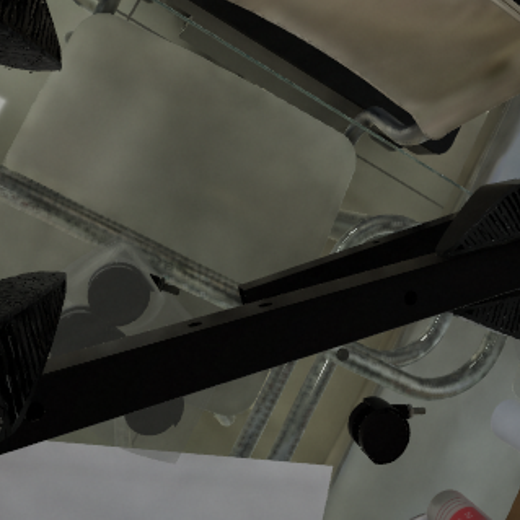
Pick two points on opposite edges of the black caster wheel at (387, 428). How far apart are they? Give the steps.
Actual span ≈ 4.9 cm
Endpoints: (353, 410), (409, 440)
Span in pixels = √((409 - 353)² + (440 - 410)²) = 64 px
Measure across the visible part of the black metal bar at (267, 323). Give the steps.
Actual span ≈ 3.1 cm
Endpoints: (260, 300), (281, 365)
Span in pixels = √((281 - 260)² + (365 - 300)²) = 68 px
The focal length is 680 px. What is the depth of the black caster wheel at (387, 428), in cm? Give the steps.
Depth = focal length × actual span / span in pixels = 680 × 4.9 / 64 = 52.1 cm
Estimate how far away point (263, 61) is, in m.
1.094
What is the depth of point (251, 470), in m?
0.537
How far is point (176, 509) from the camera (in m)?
0.519
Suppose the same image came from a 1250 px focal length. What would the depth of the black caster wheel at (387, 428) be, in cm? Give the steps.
Depth = focal length × actual span / span in pixels = 1250 × 4.9 / 64 = 95.7 cm
